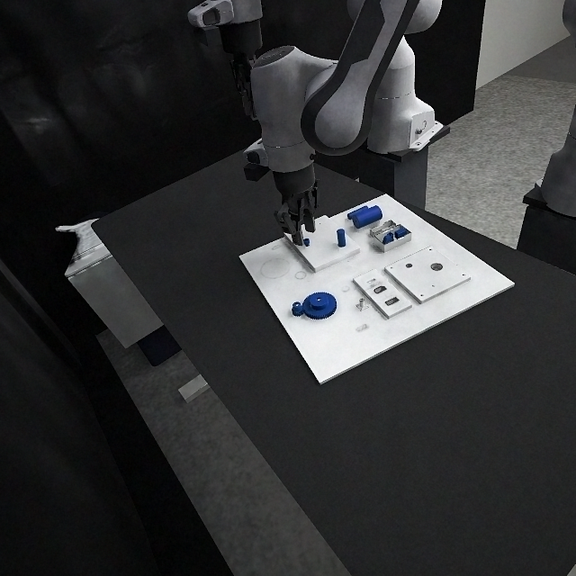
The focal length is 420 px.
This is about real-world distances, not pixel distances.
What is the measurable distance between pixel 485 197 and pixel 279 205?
5.248 ft

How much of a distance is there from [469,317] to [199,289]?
52.1 centimetres

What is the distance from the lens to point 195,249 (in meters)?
0.977

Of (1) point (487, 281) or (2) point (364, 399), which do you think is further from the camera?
(1) point (487, 281)

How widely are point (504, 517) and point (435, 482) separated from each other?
3.12 inches

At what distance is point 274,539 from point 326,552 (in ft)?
0.496

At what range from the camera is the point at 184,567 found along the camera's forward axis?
117.3cm

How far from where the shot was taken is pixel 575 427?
53.4 centimetres

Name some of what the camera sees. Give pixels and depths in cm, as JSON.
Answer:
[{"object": "white task board", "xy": [415, 283], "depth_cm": 75.0}, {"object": "large blue gear", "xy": [327, 299], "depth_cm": 74.3}, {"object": "large blue cylinder", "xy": [361, 220], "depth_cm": 89.0}]

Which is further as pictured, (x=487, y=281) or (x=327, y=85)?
(x=487, y=281)

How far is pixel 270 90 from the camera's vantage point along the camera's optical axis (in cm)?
62.9

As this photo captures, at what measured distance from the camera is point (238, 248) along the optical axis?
0.949 m

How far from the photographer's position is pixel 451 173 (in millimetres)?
2440

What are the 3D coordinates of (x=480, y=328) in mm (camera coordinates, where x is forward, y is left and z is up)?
(672, -311, -65)

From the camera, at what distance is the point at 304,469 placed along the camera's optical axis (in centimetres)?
55.7

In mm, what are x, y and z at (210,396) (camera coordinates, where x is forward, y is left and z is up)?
(1602, 300, -418)

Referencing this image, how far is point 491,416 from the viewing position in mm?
564

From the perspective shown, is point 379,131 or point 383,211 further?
point 379,131
